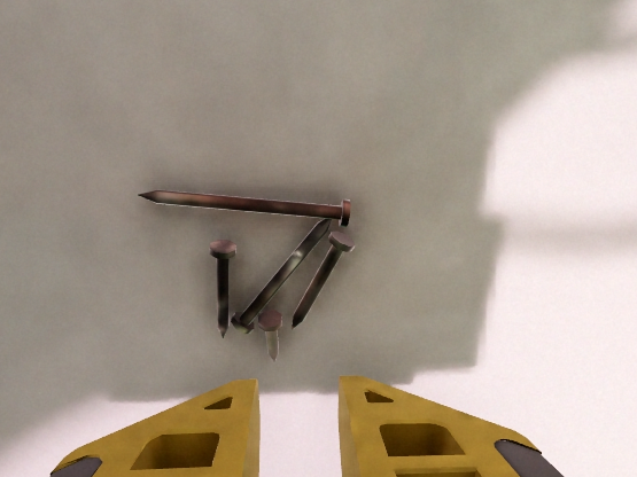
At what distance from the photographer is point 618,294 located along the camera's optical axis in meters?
0.11

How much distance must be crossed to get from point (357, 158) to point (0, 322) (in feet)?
0.30

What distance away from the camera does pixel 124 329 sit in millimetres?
105

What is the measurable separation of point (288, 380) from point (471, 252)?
5.7cm

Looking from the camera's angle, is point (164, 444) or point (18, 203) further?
point (18, 203)

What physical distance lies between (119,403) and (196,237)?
5.3 cm

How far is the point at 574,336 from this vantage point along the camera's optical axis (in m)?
0.12

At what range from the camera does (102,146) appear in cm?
8.7

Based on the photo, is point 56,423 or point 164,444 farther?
point 56,423

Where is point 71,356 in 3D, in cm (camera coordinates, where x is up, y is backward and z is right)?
(-2.9, -10.7, -6.1)

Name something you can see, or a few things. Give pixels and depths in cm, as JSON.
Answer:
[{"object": "loose nail", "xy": [239, 204], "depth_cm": 9.1}]

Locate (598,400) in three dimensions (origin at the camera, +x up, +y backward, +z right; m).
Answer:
(-0.046, -0.129, 0.080)

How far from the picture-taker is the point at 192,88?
84 mm

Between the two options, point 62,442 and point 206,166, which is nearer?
point 206,166

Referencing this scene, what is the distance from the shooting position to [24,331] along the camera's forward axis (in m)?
0.10

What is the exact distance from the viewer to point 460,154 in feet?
0.31

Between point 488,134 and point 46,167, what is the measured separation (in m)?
0.09

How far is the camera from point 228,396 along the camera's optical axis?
80mm
